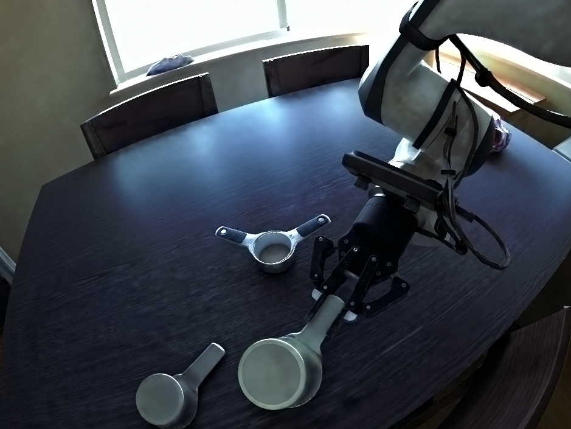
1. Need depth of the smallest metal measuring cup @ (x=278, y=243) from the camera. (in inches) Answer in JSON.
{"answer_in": 18.8}
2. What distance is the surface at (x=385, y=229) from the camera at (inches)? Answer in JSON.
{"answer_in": 12.9}
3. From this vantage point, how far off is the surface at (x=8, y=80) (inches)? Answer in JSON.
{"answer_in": 31.4}
